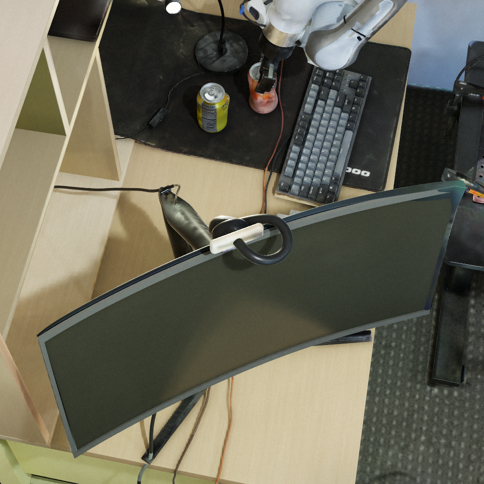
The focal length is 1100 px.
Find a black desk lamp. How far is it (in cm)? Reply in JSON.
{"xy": [221, 55], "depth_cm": 254.6}
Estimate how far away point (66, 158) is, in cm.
235.5
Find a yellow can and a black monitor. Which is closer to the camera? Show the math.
Yellow can: pixel (210, 93), depth ≈ 237.4 cm
Black monitor: pixel (297, 270), depth ≈ 182.8 cm
Compare the depths: 182.8 < 237.4
Closer to the camera: black monitor
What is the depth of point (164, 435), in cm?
209.2
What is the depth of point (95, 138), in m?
2.26
